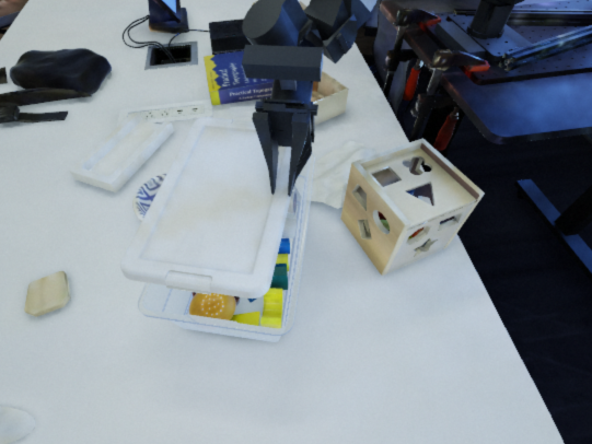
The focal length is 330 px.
As the crow flies, the wooden shape sorter cube at x=445, y=215 to the small white tray at x=102, y=173 is 0.678m.
The actual distance between the black bag at x=60, y=69 and the black tablet at x=164, y=14 is close to 0.419m.
The distance between the camera and the black tablet at x=164, y=14 comes out to 1.121m.
Judging by eye, the black bag at x=60, y=69 is 0.886m from the camera.
Relative to the camera, the small white tray at x=102, y=173 sits at a depth of 0.695m.
The spot at pixel x=525, y=293 is at a depth of 1.379m.
Of the spot at pixel x=359, y=233 and the spot at pixel x=264, y=213, the one farther from the camera is the spot at pixel x=359, y=233.
Out of the wooden shape sorter cube at x=445, y=215 and the spot at pixel x=212, y=31, the one further from the camera is the spot at pixel x=212, y=31.
